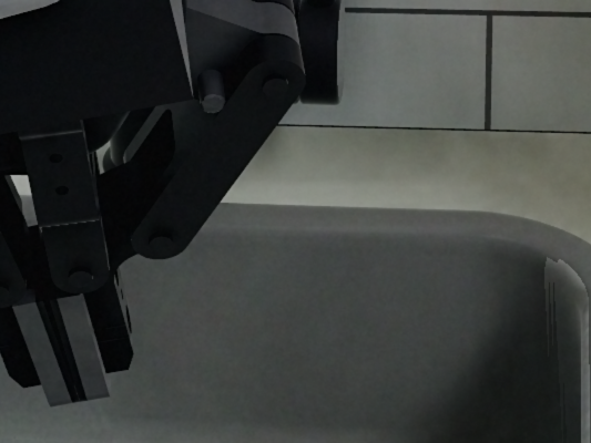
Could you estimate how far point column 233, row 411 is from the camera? 64.9 centimetres
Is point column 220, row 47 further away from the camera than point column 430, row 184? no
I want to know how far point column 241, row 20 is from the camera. 46.4 centimetres
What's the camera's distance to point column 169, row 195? 48.3 centimetres
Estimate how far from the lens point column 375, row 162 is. 66.1 centimetres
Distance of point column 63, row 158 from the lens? 46.6 centimetres
